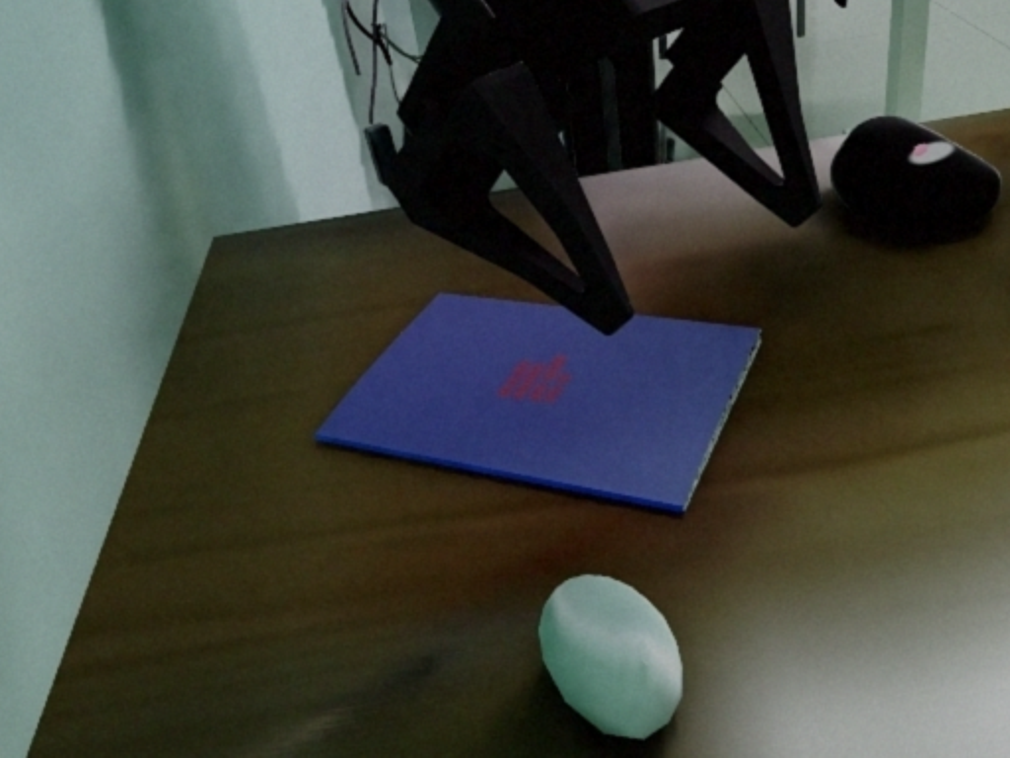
Looking at the picture, what's the actual width of the small white ball seen at (x=632, y=654)? Reply in plain English. Answer: Something like 62 mm.
Estimate the distance from the camera to the blue notebook seen at (x=551, y=391). Reply in plain English. Answer: Maybe 566 mm.
